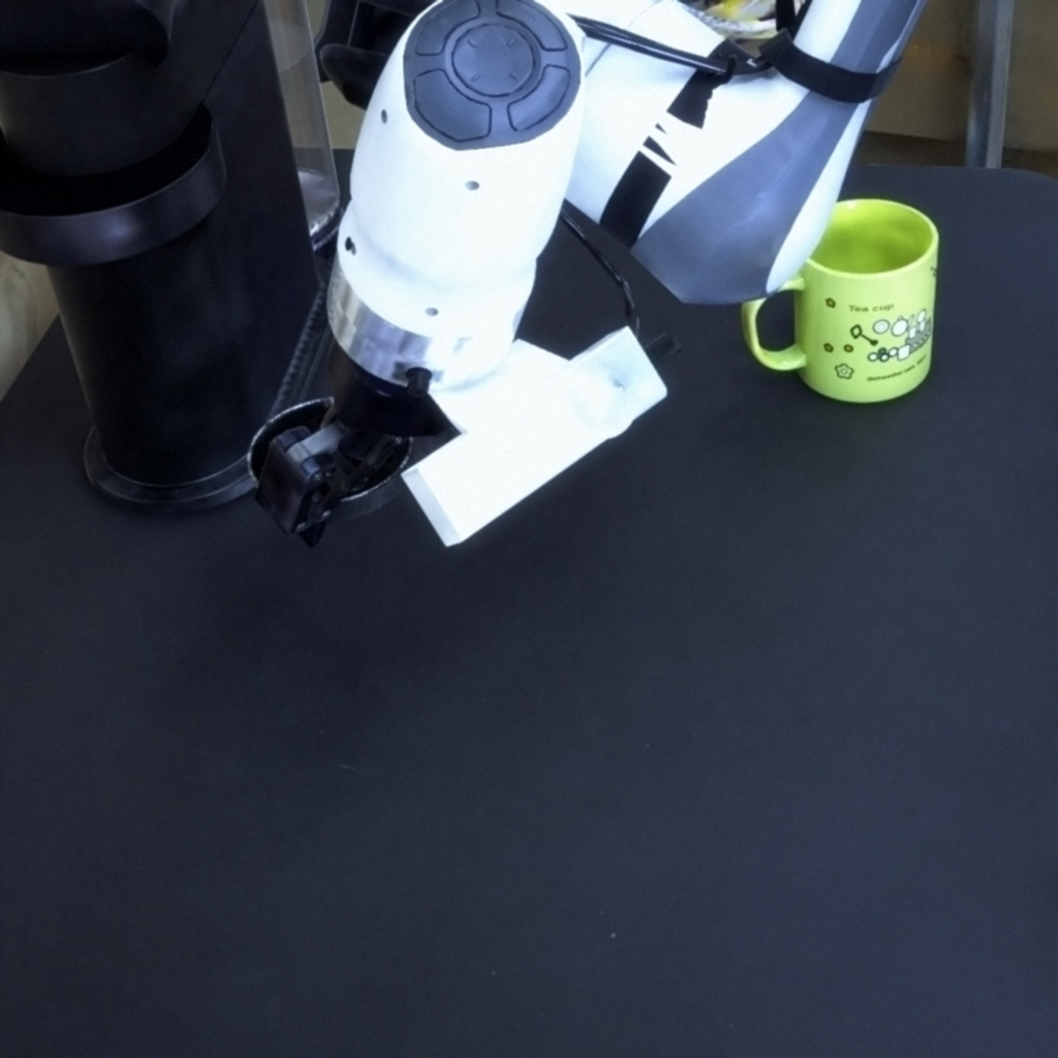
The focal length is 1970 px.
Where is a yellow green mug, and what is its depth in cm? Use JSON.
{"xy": [869, 296], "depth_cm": 116.6}
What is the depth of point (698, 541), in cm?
114.1
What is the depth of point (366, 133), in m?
0.789
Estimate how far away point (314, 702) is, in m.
1.074
